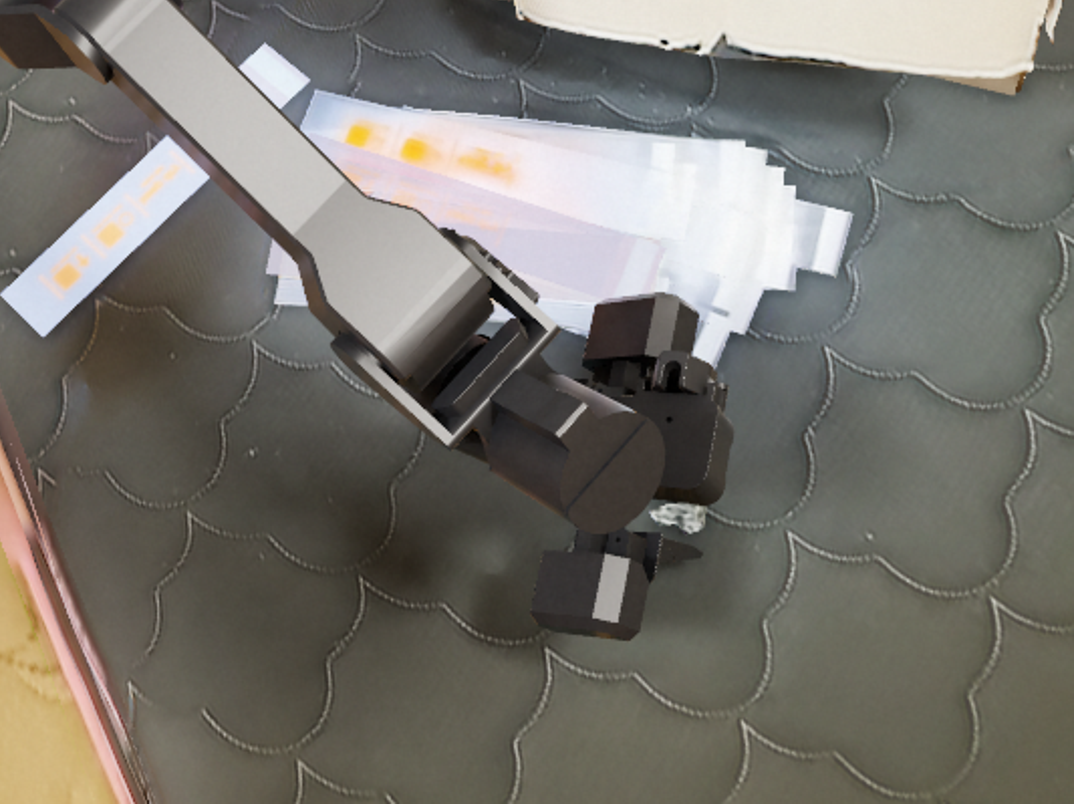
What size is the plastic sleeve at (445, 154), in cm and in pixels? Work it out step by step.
Actual size: about 24.9 cm
Edge pixels: (304, 120), (670, 208)
Size in the image = sqrt((670 - 304)^2 + (208 - 120)^2) = 376 px
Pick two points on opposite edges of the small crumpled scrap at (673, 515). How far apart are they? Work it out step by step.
Actual size: about 3.2 cm
Edge pixels: (651, 511), (705, 521)
Size in the image = sqrt((705 - 651)^2 + (521 - 511)^2) = 55 px
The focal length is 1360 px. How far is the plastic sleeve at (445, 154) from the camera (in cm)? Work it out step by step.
Depth = focal length * actual size / size in the image = 1360 * 24.9 / 376 = 90.1 cm
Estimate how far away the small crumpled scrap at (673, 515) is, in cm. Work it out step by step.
Depth = focal length * actual size / size in the image = 1360 * 3.2 / 55 = 79.1 cm
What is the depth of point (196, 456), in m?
0.848
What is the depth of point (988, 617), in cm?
76.3
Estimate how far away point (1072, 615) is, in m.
0.758
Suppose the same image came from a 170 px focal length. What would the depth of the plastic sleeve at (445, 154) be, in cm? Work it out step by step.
Depth = focal length * actual size / size in the image = 170 * 24.9 / 376 = 11.3 cm
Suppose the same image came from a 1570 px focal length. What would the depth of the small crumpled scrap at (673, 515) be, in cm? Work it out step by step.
Depth = focal length * actual size / size in the image = 1570 * 3.2 / 55 = 91.3 cm
